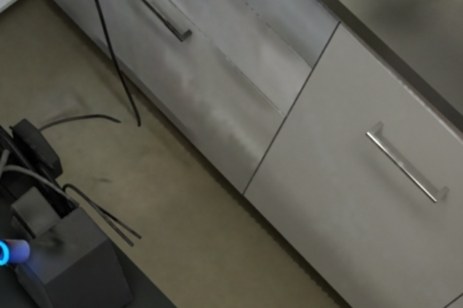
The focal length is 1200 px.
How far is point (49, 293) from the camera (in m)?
1.562
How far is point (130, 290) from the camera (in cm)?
167.1
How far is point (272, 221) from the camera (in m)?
2.641
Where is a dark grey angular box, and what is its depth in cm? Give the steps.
Pixel: (59, 266)
Edge pixels: (37, 304), (112, 247)
Size in the image = sqrt((112 - 37)^2 + (304 - 247)^2) = 94 px
Physical size ≈ 13.4 cm
Distance = focal length * physical size / size in the image = 1200 * 13.4 / 94 = 171.1 cm
